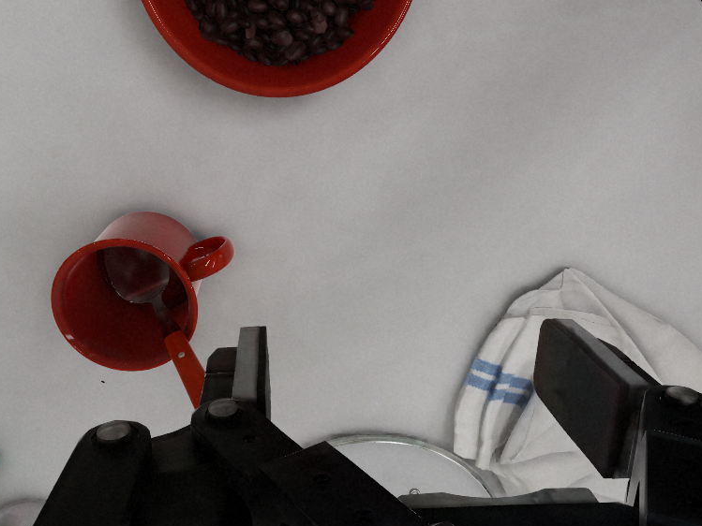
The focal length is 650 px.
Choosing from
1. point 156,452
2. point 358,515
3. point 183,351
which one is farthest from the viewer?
point 183,351

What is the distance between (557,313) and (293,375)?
8.15 inches

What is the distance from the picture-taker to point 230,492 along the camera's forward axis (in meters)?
0.112

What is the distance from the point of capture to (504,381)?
521 millimetres

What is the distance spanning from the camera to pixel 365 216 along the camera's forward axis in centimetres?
47.4

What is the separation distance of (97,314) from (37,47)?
18.3 cm

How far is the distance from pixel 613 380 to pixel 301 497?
0.248 ft

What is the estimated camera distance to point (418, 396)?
532 mm

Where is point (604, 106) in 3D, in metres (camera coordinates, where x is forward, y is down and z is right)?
(0.460, -0.108, 0.174)

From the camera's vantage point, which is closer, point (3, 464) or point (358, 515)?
point (358, 515)

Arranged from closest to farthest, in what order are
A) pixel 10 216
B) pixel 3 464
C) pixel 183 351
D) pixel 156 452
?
pixel 156 452, pixel 183 351, pixel 10 216, pixel 3 464

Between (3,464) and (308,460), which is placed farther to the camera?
(3,464)

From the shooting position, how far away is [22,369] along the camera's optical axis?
1.622 ft

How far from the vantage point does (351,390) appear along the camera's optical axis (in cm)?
52.5

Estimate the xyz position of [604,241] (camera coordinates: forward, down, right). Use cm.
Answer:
(49.7, -1.5, 18.8)

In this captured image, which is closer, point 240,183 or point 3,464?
point 240,183

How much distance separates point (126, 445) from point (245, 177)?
0.365m

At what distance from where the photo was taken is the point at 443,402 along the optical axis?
536 millimetres

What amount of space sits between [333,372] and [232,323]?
0.297 feet

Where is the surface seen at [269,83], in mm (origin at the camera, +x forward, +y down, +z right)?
(386, -107, -49)

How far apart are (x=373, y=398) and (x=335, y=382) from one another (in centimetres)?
3.5

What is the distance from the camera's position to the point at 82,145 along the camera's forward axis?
0.438 meters

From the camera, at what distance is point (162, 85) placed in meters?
0.429
